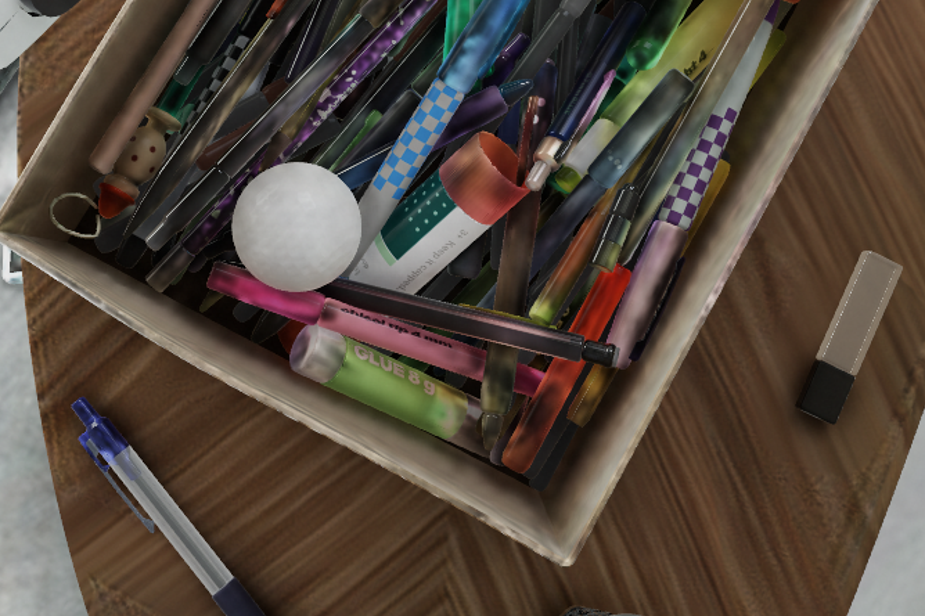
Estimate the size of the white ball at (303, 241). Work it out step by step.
Real span ~ 4.2 cm
Edges: (267, 168), (325, 284)
Span in pixels = sqrt((325 - 267)**2 + (284 - 168)**2) = 130 px
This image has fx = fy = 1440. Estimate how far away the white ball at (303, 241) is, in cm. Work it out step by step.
Distance from the camera = focal length * real span / span in pixels = 1440 * 4.2 / 130 = 46.5 cm
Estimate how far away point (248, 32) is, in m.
0.49
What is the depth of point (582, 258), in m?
0.48
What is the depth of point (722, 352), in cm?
54.2
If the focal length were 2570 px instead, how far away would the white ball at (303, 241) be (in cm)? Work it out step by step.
Distance from the camera = focal length * real span / span in pixels = 2570 * 4.2 / 130 = 83.0 cm
